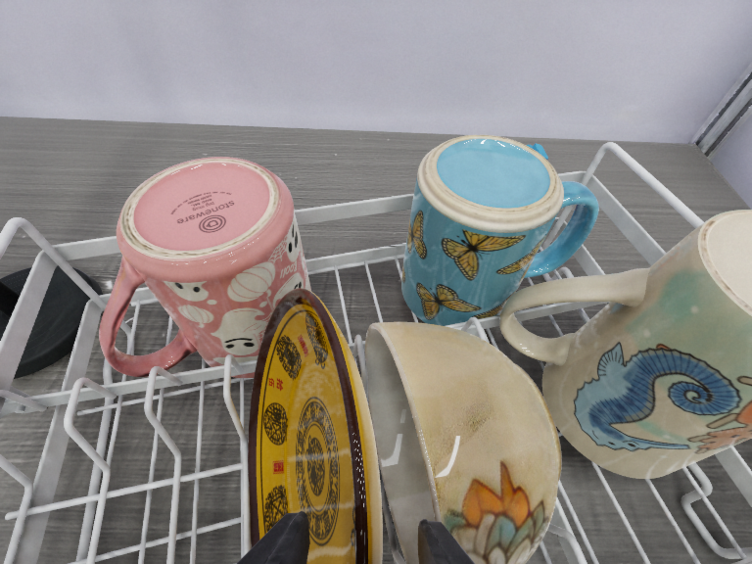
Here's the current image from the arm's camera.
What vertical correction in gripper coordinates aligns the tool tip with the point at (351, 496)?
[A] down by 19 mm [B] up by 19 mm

A

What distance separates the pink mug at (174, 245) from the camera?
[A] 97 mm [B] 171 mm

B

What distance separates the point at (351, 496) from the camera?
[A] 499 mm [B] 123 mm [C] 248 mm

B

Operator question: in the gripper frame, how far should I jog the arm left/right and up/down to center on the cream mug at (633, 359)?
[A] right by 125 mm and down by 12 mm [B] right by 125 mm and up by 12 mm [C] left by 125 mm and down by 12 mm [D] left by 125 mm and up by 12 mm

A

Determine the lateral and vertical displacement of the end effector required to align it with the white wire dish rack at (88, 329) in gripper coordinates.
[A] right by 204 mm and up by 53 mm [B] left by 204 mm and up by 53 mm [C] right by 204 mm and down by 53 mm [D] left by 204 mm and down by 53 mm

D

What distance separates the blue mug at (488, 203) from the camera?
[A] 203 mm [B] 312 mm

A

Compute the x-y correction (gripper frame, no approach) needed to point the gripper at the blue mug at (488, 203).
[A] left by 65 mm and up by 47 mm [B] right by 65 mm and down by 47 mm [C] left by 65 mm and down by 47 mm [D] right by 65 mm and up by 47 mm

D

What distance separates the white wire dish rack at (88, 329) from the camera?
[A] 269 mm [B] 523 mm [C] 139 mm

A

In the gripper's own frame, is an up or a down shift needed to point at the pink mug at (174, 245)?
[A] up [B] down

A

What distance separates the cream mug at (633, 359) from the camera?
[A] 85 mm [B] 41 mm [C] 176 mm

C

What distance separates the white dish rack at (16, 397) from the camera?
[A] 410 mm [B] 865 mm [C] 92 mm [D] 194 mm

D

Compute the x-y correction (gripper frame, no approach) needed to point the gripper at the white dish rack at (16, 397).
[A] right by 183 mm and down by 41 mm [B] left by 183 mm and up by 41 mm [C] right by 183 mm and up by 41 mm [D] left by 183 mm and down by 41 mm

D

